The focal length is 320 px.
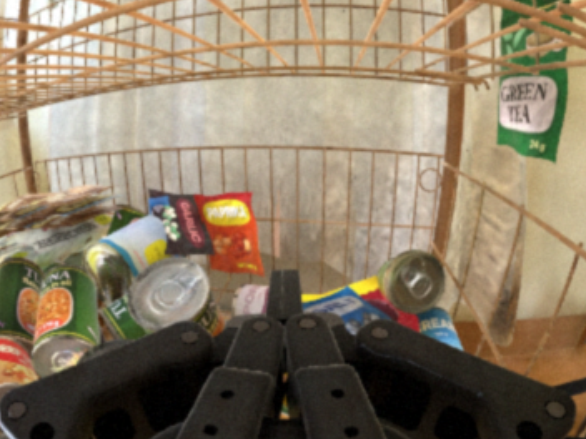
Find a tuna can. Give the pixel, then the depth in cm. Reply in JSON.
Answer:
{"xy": [55, 313], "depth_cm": 16.7}

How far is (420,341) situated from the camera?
0.069 metres

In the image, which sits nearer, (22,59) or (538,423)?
(538,423)

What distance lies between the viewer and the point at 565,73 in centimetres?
12.4

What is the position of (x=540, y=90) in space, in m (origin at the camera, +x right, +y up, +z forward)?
(0.155, 0.083, 0.146)

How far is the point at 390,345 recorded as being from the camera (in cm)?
6.9

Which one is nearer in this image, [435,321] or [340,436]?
[340,436]

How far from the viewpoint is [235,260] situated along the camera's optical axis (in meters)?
0.324

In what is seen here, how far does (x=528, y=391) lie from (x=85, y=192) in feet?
1.301

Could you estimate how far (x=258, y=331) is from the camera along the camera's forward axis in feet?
0.248

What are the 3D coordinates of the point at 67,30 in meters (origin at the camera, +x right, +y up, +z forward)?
(-0.080, 0.069, 0.080)

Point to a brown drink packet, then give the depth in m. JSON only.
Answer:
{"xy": [74, 208], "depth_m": 0.294}

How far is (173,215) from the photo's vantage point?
33.1 centimetres

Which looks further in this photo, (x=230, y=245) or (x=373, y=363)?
(x=230, y=245)

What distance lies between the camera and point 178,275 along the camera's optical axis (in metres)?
0.189

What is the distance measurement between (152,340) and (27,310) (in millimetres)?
206

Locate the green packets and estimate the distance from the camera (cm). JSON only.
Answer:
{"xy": [533, 112], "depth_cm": 15.2}

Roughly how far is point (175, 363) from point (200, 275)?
0.422ft

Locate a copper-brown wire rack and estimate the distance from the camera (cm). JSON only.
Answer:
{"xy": [453, 155], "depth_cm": 31.5}

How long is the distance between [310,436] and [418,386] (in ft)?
0.140

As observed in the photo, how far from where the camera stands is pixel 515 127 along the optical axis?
0.585 ft
